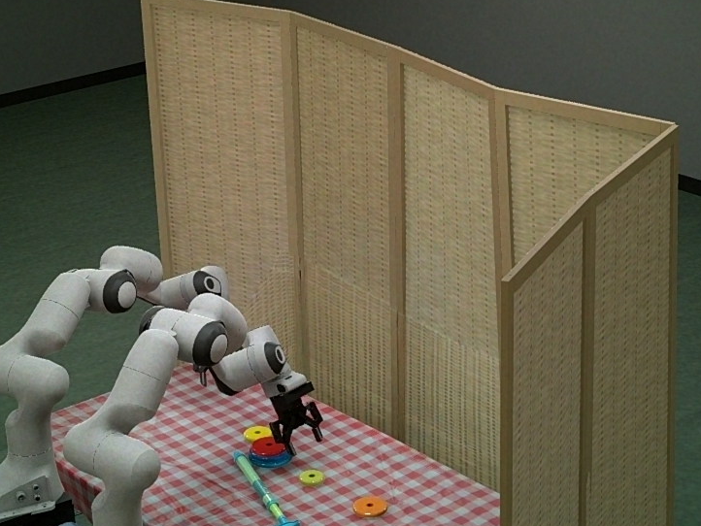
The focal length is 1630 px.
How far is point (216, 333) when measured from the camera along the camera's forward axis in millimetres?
3711

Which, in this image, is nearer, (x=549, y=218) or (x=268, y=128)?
(x=549, y=218)

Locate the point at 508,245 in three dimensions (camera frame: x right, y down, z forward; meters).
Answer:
(0.407, -0.046, 4.215)

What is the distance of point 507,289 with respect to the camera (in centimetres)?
295.1

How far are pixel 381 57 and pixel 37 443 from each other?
143.2cm

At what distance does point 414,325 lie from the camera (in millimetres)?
4710

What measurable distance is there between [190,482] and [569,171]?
1.255 m

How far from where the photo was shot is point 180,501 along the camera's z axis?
4138 millimetres

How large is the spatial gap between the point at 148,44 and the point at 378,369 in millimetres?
1303

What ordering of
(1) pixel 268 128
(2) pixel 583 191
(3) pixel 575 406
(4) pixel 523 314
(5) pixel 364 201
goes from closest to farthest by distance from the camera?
1. (4) pixel 523 314
2. (3) pixel 575 406
3. (2) pixel 583 191
4. (5) pixel 364 201
5. (1) pixel 268 128

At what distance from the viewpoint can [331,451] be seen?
4.355 m

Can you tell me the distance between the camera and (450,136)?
4.337 meters

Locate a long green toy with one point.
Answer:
(274, 509)

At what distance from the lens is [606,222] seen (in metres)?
3.463

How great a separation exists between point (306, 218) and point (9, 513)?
146.5 cm

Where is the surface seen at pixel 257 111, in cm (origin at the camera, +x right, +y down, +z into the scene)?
(-29.1, -47.6, 512.3)

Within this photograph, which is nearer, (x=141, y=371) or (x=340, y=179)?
(x=141, y=371)

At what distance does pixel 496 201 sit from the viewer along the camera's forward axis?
4196 millimetres

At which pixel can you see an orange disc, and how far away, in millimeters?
(361,507), 4060 millimeters
